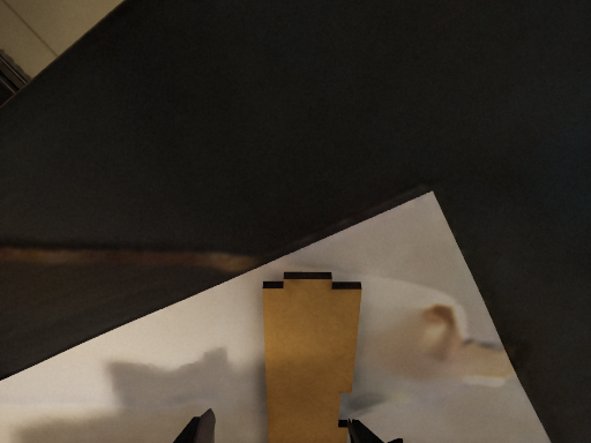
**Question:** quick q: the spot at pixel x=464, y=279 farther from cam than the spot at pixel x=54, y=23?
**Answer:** No

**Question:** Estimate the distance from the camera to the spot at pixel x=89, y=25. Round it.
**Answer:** 33 inches

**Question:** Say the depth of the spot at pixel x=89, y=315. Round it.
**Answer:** 5 inches

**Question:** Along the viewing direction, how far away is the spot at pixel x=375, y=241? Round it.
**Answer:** 4 inches

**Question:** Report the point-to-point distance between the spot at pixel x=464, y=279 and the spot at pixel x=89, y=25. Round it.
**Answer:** 33 inches

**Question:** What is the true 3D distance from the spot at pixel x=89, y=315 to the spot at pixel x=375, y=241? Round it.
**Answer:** 3 inches

